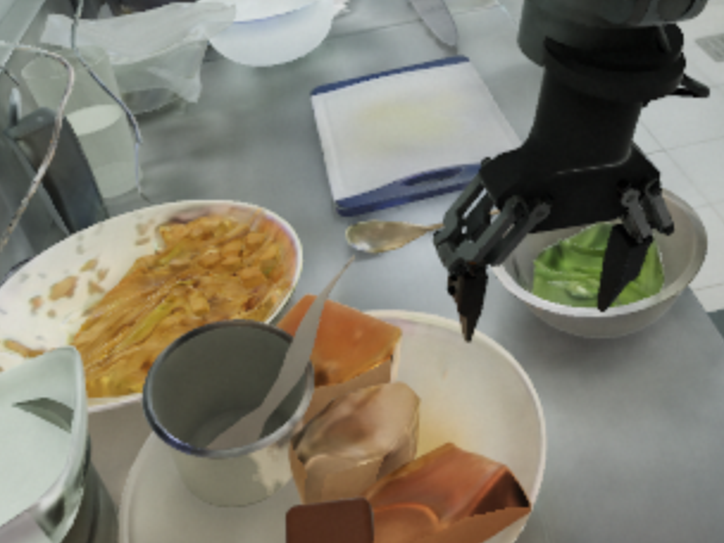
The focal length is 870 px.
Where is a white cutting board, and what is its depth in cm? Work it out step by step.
Pixel: (453, 127)
Endpoints: (324, 153), (502, 114)
Apparent size = √((502 - 324)² + (153 - 114)²) = 182 px
True size ≈ 19.7 cm
Distance from the camera = focal length × true size / apparent size = 870 × 19.7 / 182 = 94.2 cm
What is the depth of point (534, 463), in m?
0.512
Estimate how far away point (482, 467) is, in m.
0.481
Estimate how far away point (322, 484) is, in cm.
49.8
